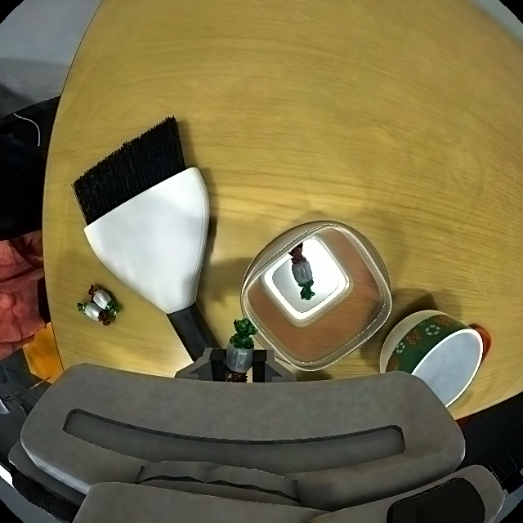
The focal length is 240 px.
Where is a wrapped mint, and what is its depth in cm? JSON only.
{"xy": [239, 346], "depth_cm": 15.0}
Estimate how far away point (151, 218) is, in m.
0.22
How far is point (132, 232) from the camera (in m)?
0.22
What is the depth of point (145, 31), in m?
0.19
